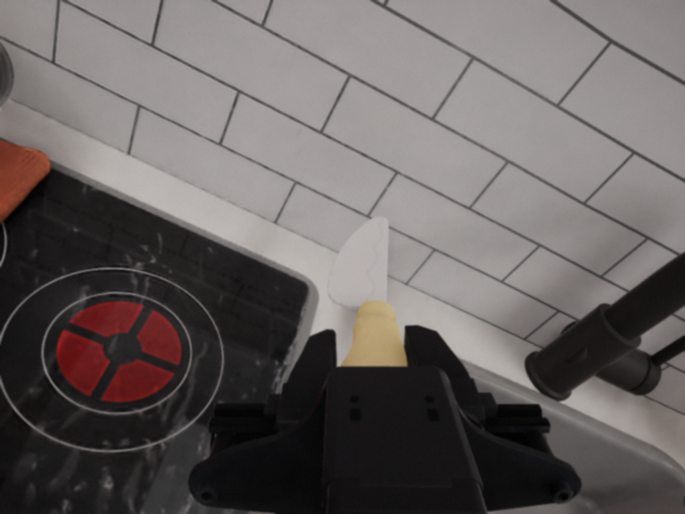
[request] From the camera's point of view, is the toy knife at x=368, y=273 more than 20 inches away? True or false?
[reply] False.
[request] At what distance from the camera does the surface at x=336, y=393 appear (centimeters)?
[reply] 11.0 centimeters.
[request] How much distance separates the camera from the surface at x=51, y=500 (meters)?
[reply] 0.174 meters.
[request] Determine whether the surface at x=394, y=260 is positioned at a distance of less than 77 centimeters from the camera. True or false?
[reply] True.
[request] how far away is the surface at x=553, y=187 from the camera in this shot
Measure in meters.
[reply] 0.284 meters.
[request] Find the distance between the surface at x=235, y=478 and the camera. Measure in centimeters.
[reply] 13.0 centimeters.
